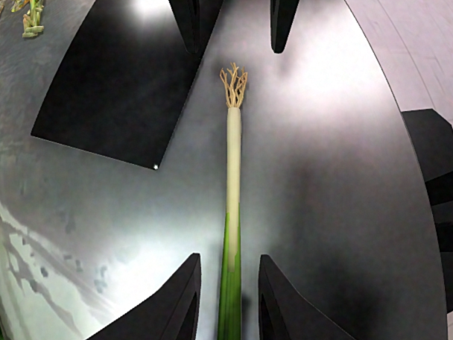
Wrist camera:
Q: From the jaws, how far left or right is the surface at column 435, row 272 in centimeters? Answer in JSON. Use signs: + is right.
A: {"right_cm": 10.7}
Q: how far up or down should you move the gripper, in its own frame, to line up on the root tuft at column 239, row 101 in centimeters? Answer in JSON. Count up as positive.
A: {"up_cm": 5.1}
Q: How far am I from the surface at column 367, row 194, measured at the fingertips in centimeters? Answer in JSON.
A: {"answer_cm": 7.4}
Q: depth from camera for the root tuft at column 239, row 101
(in centimeters) Answer in JSON.
A: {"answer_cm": 13.7}
Q: Along the hand's up/down axis, how far is the surface at column 435, row 272 from the gripper's pointing line in centimeters? Answer in JSON. Count up as positive.
A: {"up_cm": -1.6}
